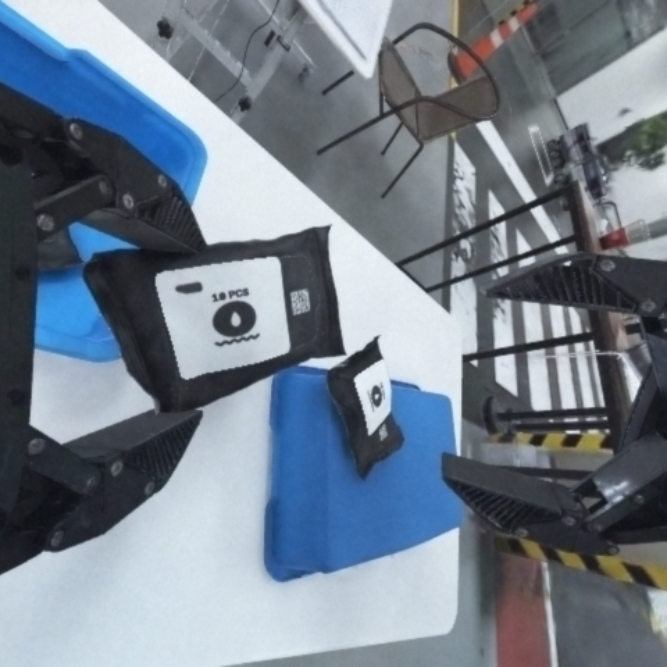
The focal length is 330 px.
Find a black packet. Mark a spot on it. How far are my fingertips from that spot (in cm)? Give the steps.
Where the fingertips would meet: pixel (193, 333), depth ≈ 18.9 cm
Black packet: pixel (225, 291), depth ≈ 16.3 cm
Forward = object depth - fingertip depth = 16.3 - 18.9 = -2.6 cm
Right of the fingertips ≈ 2.5 cm
Down from the fingertips ≈ -2.1 cm
Straight-line distance = √(forward² + right² + down²) = √((-2.6)² + 2.5² + (-2.1)²) = 4.2 cm
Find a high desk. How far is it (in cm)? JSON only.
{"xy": [588, 228], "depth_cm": 125.0}
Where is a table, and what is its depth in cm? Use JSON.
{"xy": [168, 24], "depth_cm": 93.0}
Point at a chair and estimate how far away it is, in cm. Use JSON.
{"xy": [402, 99], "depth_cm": 167.7}
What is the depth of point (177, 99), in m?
0.411
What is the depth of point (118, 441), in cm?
12.4
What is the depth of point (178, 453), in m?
0.153
